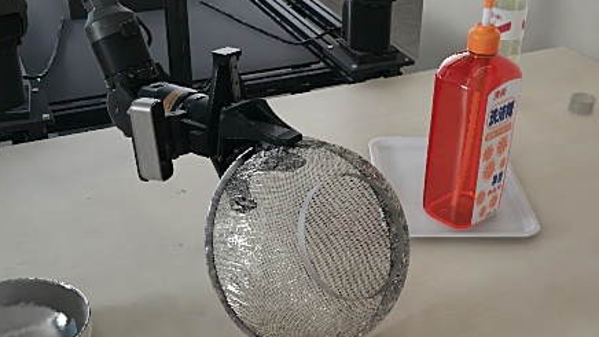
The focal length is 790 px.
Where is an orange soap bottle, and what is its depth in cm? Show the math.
Position in the image: (459, 189)
Endpoints: (432, 95), (516, 110)
Span in pixels = sqrt((516 - 432)**2 + (110 - 95)**2) = 85 px
Actual span ~ 10.0 cm
Distance from the camera = focal length * actual span / span in pixels = 790 * 10.0 / 85 = 92.9 cm
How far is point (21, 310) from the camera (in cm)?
77.7
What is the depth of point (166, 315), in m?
0.814
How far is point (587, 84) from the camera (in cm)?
136.3
